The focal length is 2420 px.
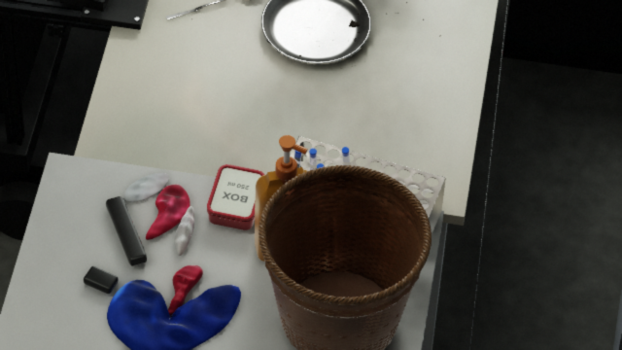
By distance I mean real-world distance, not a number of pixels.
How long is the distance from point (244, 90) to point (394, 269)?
0.523m

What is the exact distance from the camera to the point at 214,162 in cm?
425.3

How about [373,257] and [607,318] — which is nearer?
[373,257]

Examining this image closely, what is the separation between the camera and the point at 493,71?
5.403 metres

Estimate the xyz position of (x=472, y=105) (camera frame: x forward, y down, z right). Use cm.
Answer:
(435.4, -12.5, 29.2)

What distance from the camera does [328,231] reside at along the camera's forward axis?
4028 mm

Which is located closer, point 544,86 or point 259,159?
point 259,159

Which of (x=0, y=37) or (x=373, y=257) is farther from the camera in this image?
(x=0, y=37)

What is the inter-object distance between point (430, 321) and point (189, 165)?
582 mm

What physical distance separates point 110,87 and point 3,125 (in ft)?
2.122

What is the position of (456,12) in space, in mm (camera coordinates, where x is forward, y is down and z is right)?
(4495, -303, 270)

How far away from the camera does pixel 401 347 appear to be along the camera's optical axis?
13.138 feet

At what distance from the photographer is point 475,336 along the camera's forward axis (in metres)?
4.951

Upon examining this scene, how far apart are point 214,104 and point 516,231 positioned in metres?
1.025

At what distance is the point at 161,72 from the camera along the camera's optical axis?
4.381 metres

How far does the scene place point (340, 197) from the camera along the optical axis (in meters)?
3.978

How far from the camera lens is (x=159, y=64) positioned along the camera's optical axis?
4.392m
